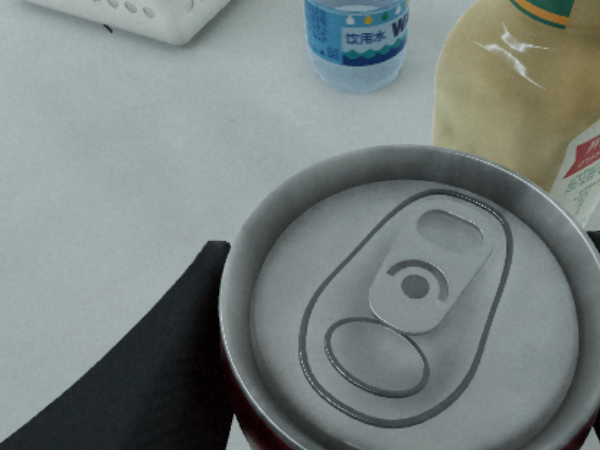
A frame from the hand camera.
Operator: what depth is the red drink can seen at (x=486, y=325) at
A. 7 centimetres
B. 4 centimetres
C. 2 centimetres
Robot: A. 7 centimetres
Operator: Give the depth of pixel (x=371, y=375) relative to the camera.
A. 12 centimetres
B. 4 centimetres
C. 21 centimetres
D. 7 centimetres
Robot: D. 7 centimetres
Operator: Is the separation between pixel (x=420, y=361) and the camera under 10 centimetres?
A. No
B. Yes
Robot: B. Yes
